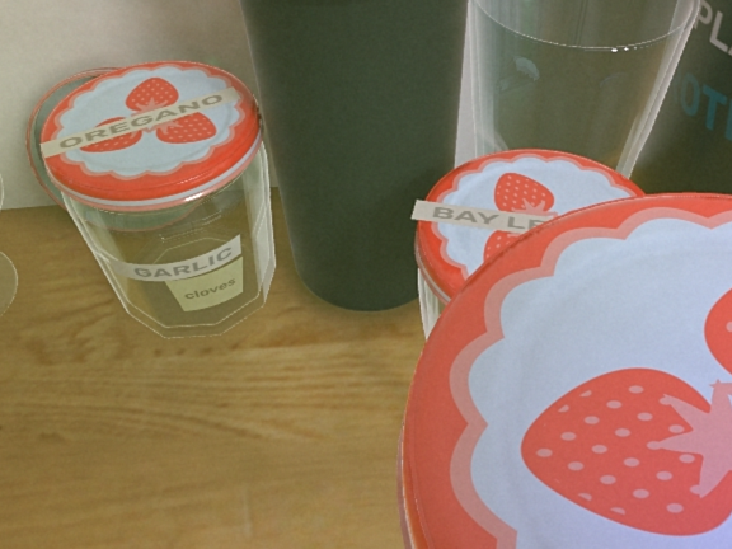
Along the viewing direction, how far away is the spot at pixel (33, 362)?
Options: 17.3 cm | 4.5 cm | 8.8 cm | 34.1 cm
34.1 cm
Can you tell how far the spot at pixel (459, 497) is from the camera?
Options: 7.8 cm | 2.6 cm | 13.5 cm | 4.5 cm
7.8 cm
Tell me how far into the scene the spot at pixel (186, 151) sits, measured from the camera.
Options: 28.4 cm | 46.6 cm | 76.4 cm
28.4 cm
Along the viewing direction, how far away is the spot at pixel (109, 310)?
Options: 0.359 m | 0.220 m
0.359 m
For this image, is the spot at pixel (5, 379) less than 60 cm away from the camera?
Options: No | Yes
Yes
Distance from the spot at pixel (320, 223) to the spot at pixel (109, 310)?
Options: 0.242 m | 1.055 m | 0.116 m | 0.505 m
0.116 m
